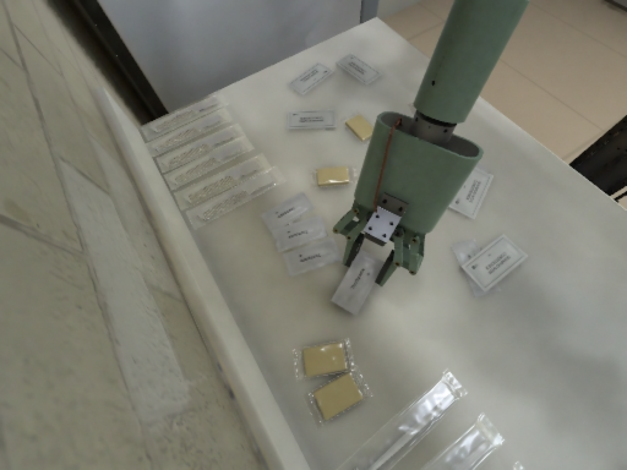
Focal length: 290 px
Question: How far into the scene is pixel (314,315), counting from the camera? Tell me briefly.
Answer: 41.2 centimeters or so.

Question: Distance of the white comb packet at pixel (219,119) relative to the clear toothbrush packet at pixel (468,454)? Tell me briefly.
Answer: Just about 63.7 centimeters.

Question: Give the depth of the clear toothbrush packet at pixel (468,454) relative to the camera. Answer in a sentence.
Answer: It's about 33.2 centimeters away.

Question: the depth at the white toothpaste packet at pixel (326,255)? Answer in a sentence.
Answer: The depth is 44.4 centimeters.

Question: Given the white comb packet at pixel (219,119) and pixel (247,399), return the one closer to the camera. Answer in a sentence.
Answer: The closer one is pixel (247,399).

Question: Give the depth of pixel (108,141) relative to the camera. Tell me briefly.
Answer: About 39.8 centimeters from the camera.

